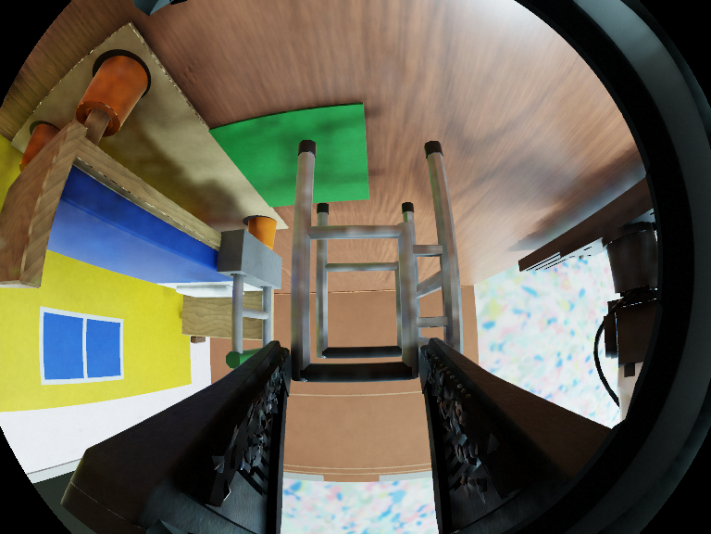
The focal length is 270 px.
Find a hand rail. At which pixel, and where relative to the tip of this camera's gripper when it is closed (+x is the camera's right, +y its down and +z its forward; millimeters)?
(238, 310), offset (-76, -4, 64)

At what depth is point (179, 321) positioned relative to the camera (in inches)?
11.48

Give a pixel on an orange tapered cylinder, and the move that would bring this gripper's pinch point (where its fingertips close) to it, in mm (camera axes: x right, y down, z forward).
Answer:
[120, 85], offset (-97, -108, -34)

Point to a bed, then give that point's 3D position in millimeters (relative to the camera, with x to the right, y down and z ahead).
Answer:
(133,234), at (-100, -15, 91)

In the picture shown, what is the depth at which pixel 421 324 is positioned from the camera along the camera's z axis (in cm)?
9.6

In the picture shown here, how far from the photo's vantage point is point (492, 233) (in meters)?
0.318

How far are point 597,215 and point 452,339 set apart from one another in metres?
0.254

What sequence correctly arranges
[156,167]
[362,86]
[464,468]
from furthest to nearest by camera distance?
[156,167], [362,86], [464,468]

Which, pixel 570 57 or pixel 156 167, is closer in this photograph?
pixel 570 57

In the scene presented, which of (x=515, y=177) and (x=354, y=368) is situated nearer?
(x=354, y=368)

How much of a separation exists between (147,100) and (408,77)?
133 millimetres

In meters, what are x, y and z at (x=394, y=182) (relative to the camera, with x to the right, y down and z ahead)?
(0.031, -0.067, 0.202)

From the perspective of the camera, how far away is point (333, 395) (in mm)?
703

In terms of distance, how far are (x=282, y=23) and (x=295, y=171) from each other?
0.109 meters

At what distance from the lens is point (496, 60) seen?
0.086 metres

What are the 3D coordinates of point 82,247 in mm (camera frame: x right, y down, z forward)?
(-155, -11, 96)

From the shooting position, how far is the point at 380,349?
0.158 meters

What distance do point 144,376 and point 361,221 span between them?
0.299 metres

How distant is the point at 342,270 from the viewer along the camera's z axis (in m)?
0.170

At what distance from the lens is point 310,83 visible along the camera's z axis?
0.107 m
